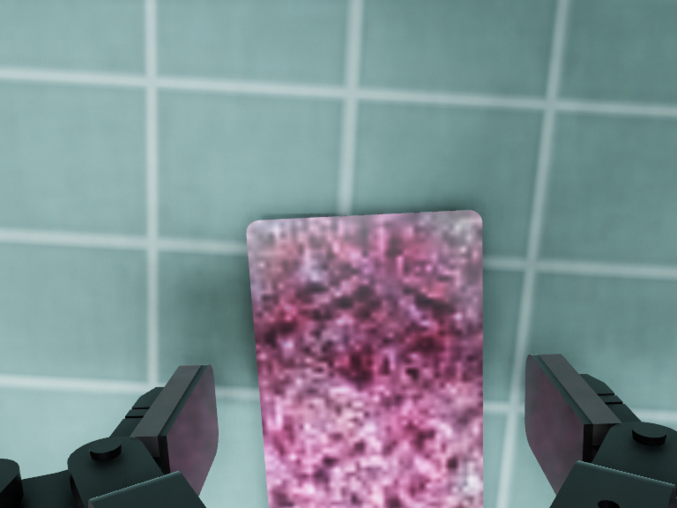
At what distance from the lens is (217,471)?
17.5cm

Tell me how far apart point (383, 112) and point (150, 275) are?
70 millimetres

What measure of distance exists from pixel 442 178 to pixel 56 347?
10.7cm

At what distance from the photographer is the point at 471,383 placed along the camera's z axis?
16.6 cm

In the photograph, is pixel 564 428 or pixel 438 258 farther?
pixel 438 258

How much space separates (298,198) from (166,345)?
0.051 m

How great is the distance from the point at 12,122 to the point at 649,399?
173 mm

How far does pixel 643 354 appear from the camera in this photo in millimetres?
167

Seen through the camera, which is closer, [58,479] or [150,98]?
[58,479]

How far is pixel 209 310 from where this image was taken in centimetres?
16.5

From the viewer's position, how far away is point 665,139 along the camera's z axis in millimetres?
155

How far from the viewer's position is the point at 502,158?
156 mm

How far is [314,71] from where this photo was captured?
153mm

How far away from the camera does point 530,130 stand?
0.155 meters

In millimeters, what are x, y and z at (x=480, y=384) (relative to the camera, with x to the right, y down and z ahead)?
(36, 33, 166)

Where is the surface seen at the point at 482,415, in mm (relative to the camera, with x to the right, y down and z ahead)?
(37, 41, 168)

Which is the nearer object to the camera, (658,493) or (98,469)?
(658,493)

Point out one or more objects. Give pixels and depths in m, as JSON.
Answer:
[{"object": "playing card", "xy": [341, 420], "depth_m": 0.168}]
